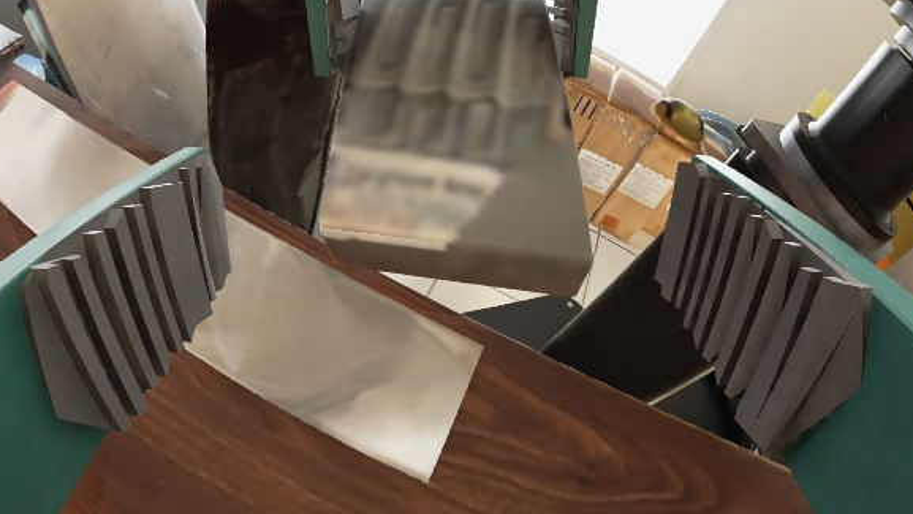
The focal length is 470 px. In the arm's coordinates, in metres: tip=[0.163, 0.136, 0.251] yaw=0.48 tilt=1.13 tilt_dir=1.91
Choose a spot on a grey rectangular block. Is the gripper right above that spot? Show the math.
Grey rectangular block: pixel (480, 122)
Going straight down, the gripper lands at: (340, 455)
Gap right in the picture ≈ 0.010 m
Gap up in the picture ≈ 0.037 m
Picture right, in the arm's axes = (cos(yaw), sin(yaw)) = (cos(0.48), sin(0.48)) = (0.887, 0.462)
Picture up, in the arm's axes = (-sin(yaw), cos(yaw)) = (-0.462, 0.887)
Move = gap right × picture right + gap up × picture up = 0.010 × (0.887, 0.462) + 0.037 × (-0.462, 0.887) = (-0.008, 0.037) m
New position = tip + move = (0.163, 0.136) + (-0.008, 0.037) = (0.155, 0.173) m
Distance to move = √((-0.008)² + 0.037²) = 0.038 m
Lined up (within 0.02 m)? 0.038 ≥ 0.02, so no
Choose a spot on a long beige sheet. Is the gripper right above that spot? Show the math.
Long beige sheet: pixel (399, 413)
Going straight down, the gripper lands at: (340, 455)
Gap right in the picture ≈ 0.032 m
Gap up in the picture ≈ 0.029 m
Picture right, in the arm's axes = (cos(yaw), sin(yaw)) = (cos(0.48), sin(0.48)) = (0.887, 0.462)
Picture up, in the arm's axes = (-sin(yaw), cos(yaw)) = (-0.462, 0.887)
Move = gap right × picture right + gap up × picture up = 0.032 × (0.887, 0.462) + 0.029 × (-0.462, 0.887) = (0.015, 0.041) m
New position = tip + move = (0.163, 0.136) + (0.015, 0.041) = (0.178, 0.177) m
Distance to move = √(0.015² + 0.041²) = 0.044 m
Lined up (within 0.02 m)? 0.044 ≥ 0.02, so no
